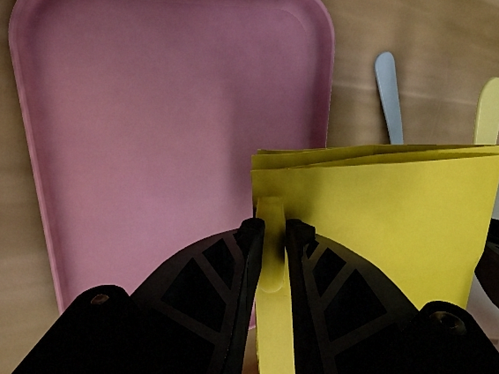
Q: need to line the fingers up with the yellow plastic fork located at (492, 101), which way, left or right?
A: Right.
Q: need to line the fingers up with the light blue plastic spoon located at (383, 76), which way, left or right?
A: Right.
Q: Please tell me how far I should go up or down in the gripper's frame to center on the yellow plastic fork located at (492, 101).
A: Up: 38 millimeters.
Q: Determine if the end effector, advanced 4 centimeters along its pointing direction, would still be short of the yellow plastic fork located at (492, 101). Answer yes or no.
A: Yes.
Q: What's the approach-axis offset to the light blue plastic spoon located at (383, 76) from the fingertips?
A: 167 millimeters.
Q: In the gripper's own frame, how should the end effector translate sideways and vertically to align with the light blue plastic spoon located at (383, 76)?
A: Right: 84 millimeters and up: 46 millimeters.
